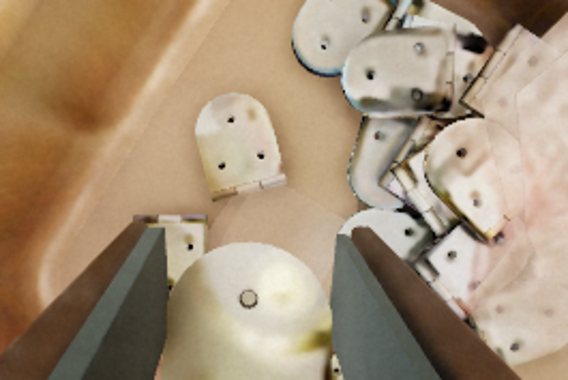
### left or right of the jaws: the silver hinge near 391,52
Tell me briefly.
Right, judging by the image.

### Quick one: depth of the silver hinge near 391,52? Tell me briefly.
Roughly 156 mm from the viewpoint.

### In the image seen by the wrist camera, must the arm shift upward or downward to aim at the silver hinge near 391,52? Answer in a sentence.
It's up.

